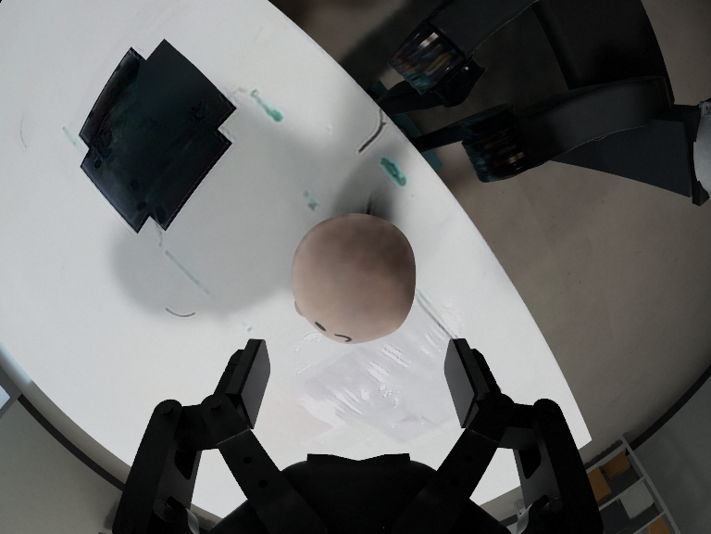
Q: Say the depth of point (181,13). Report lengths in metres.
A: About 0.165 metres from the camera.
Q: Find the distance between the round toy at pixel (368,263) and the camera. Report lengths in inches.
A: 7.0 inches.
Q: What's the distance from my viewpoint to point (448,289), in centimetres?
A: 26.8 centimetres from the camera.
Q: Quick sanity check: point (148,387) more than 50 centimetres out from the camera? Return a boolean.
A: false
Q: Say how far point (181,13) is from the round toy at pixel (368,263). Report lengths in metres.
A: roughly 0.261 metres
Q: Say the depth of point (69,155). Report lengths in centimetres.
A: It's 20.4 centimetres away.
